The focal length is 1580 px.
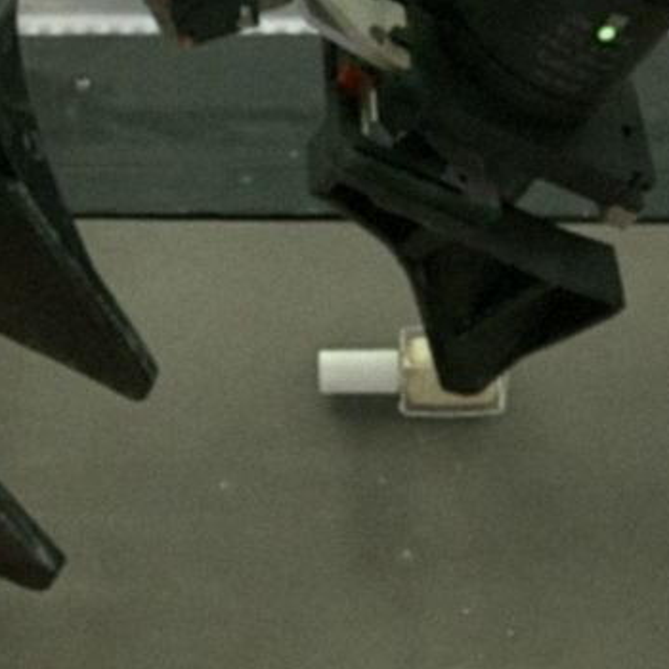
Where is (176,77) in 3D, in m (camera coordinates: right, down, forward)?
(-0.069, -0.113, 0.694)

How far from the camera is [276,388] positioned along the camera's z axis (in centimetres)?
58.2

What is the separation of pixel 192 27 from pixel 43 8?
0.335 metres

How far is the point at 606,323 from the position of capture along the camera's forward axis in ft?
1.992

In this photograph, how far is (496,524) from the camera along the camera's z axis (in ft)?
1.782

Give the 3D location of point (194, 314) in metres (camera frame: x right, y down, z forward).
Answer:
(-0.054, -0.008, 0.606)

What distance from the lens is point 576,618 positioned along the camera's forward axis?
0.519 meters

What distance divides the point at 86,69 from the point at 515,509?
0.288 metres

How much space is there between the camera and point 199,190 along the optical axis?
650mm

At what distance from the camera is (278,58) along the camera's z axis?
0.703 m

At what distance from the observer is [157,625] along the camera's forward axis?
0.512m

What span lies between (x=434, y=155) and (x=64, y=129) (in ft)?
0.915

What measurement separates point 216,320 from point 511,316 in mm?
154

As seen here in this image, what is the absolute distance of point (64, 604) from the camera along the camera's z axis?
517 millimetres
